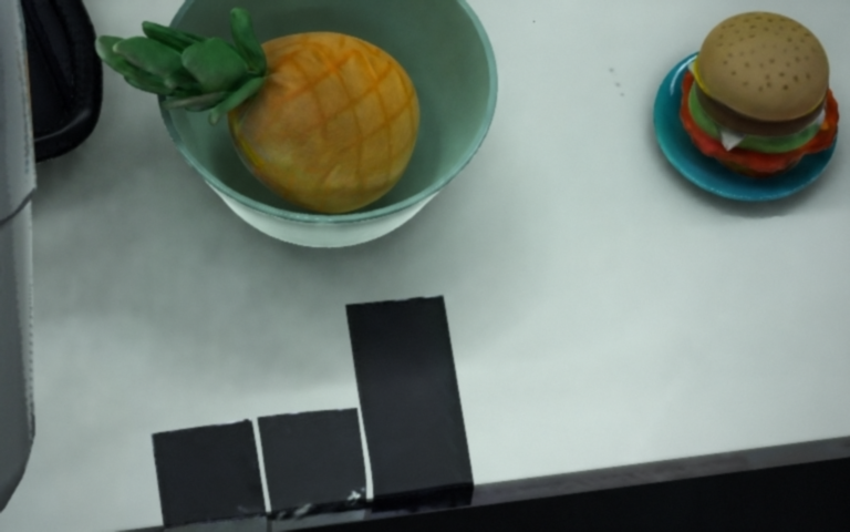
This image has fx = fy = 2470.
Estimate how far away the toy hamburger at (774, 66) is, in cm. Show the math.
True span ~ 6.6 cm
Endpoints: (698, 66), (828, 66)
Apparent span = 828 - 698 = 130 px
Distance from the camera = focal length * true span / apparent span = 2470 * 6.6 / 130 = 125.4 cm
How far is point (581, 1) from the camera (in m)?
1.353
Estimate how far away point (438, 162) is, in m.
1.263
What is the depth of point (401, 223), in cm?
123.1
